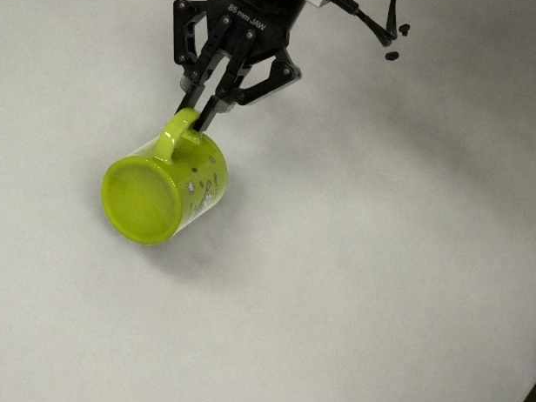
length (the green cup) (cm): 12.4
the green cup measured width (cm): 8.3
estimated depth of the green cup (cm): 97.6
